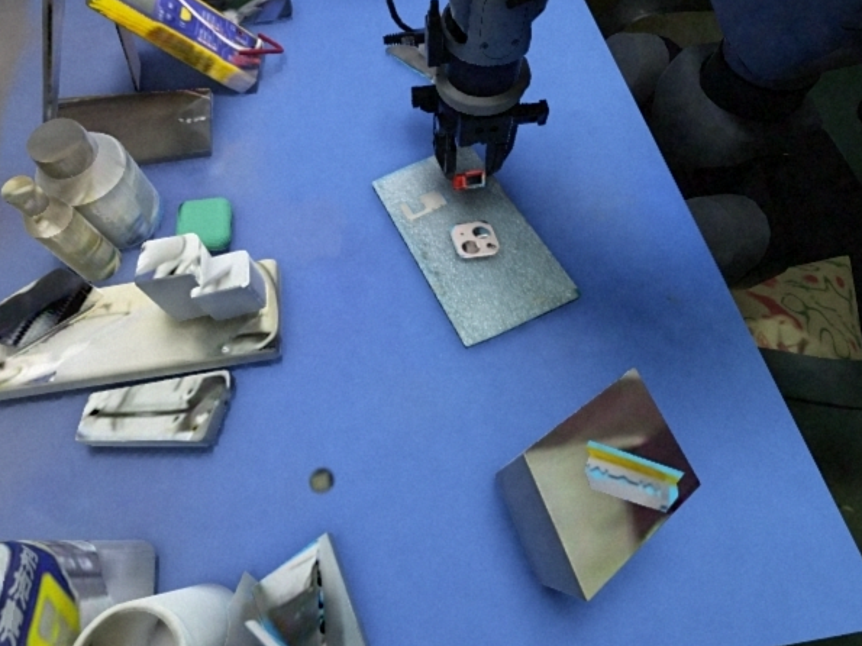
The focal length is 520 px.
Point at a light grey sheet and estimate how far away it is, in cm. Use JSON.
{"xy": [499, 290], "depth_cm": 41.9}
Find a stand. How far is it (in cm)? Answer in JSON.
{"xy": [162, 120], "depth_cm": 50.3}
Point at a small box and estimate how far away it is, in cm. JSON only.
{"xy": [558, 496], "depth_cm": 26.2}
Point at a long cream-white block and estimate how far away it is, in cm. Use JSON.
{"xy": [226, 317], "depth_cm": 38.7}
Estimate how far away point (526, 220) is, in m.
0.446
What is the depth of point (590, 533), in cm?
25.4
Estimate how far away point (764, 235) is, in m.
0.483
